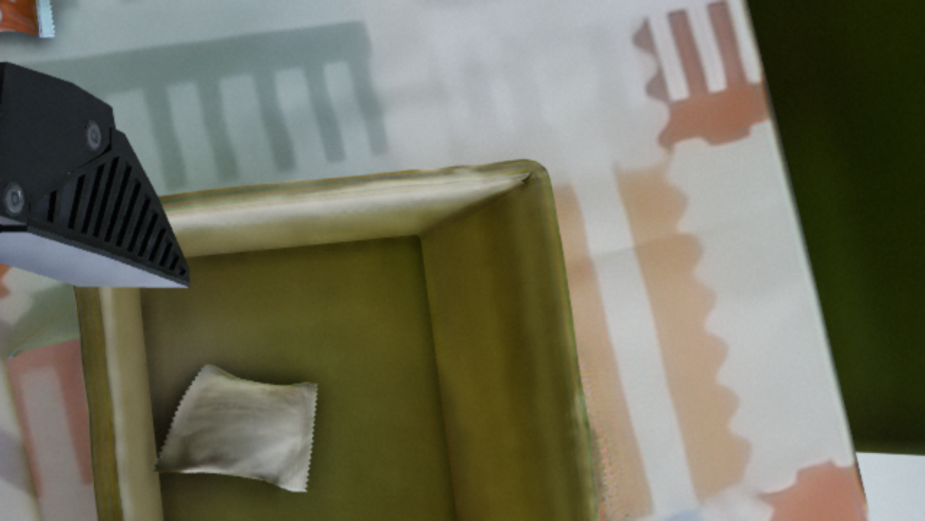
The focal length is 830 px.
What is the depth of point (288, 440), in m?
0.351
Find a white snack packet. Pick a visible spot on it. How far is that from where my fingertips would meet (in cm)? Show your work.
Where the fingertips would meet: at (133, 414), depth ≈ 19.8 cm
White snack packet: at (220, 403), depth ≈ 35.2 cm
Forward = object depth − fingertip depth = 35.2 − 19.8 = 15.4 cm
Right of the fingertips ≈ -2.4 cm
Down from the fingertips ≈ 2.4 cm
Straight-line distance = √(forward² + right² + down²) = √(15.4² + (-2.4)² + 2.4²) = 15.8 cm
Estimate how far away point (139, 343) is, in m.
0.349
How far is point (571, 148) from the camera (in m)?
0.437
